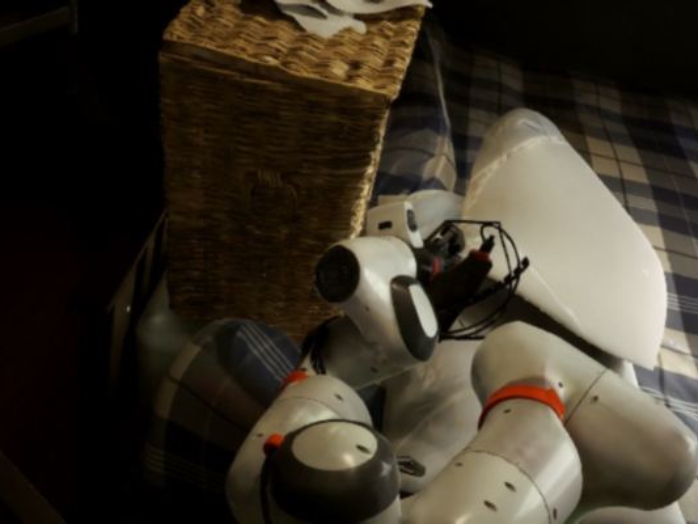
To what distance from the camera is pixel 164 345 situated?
1.498 metres

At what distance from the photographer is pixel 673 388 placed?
1.582 meters

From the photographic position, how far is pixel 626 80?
2.614 meters

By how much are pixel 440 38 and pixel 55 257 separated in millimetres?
1293

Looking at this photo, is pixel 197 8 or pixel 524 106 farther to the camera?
pixel 524 106

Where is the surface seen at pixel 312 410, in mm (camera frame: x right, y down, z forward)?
(-35, 142, 824)

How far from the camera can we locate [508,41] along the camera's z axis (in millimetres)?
2597

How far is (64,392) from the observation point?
2208mm

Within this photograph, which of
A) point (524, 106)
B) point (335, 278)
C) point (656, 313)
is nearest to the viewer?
point (335, 278)

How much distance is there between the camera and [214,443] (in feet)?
4.643

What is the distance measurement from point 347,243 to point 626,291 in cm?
62.2

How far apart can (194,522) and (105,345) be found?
0.481 metres

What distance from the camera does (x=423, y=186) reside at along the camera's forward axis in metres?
1.797

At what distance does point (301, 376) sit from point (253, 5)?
58.5 centimetres

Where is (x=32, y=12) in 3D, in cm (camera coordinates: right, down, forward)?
(-32.8, -25.9, 90.0)

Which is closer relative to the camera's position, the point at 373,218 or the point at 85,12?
the point at 373,218

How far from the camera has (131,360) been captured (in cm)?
157.9

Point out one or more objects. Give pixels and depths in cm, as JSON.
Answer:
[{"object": "white pillow", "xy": [521, 184], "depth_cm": 159.3}]
